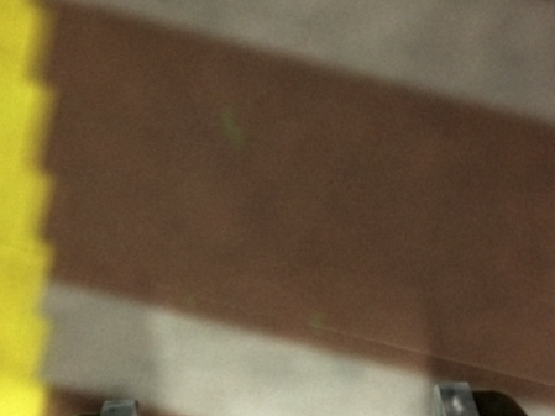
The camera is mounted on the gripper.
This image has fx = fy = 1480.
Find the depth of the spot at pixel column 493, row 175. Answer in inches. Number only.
3.7

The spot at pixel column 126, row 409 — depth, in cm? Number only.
8.6

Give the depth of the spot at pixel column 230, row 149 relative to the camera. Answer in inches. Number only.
3.7

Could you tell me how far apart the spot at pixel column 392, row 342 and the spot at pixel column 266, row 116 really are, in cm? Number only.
1.8

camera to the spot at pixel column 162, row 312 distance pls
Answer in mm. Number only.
98

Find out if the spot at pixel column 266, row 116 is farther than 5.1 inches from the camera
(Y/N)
N

